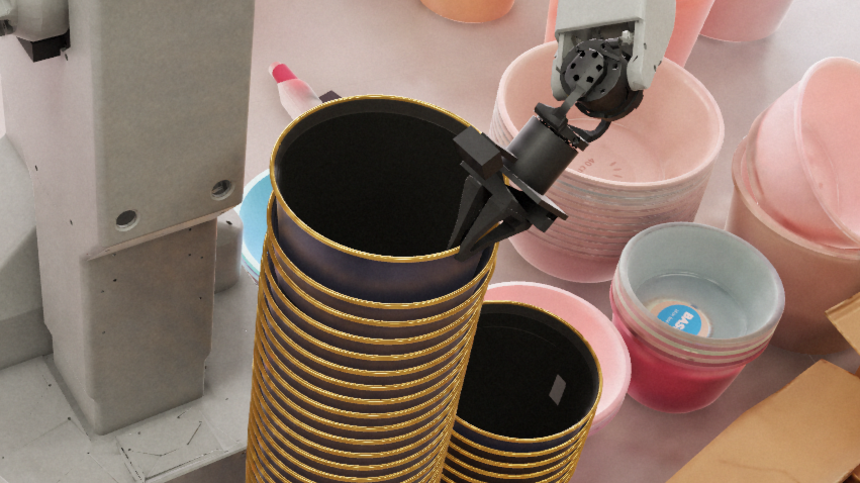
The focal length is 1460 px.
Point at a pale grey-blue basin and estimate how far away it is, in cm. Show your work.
Location: (718, 281)
Opposite edges: (620, 257), (783, 311)
Apparent size = sqrt((783 - 620)**2 + (311 - 257)**2) = 172 px
Physical size ~ 27.1 cm
Depth = focal length * physical size / apparent size = 1460 * 27.1 / 172 = 230.0 cm
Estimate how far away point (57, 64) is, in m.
1.56
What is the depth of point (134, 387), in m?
1.96
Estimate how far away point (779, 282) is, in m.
2.38
